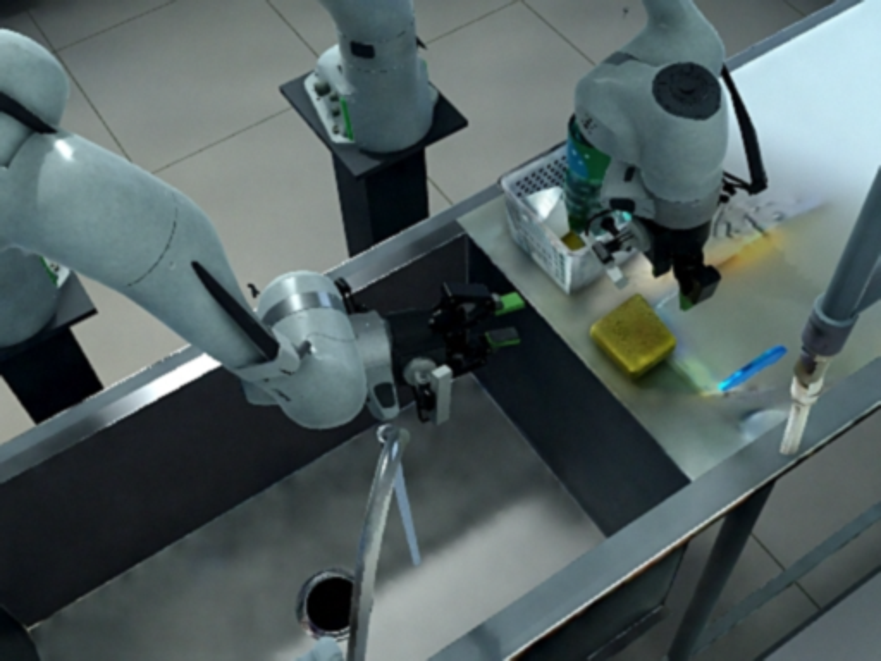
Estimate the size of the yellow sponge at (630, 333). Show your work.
Actual size ≈ 9.2 cm
Edges: (612, 310), (654, 364)
Size in the image = √((654 − 612)² + (364 − 310)²) = 68 px
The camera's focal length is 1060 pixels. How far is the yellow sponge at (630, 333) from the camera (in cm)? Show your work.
Distance = focal length × actual size ÷ size in the image = 1060 × 9.2 ÷ 68 = 143.4 cm
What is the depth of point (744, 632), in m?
2.071
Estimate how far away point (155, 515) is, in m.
1.550
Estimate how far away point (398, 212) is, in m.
1.778
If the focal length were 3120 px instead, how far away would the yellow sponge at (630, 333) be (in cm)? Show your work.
Distance = focal length × actual size ÷ size in the image = 3120 × 9.2 ÷ 68 = 422.1 cm
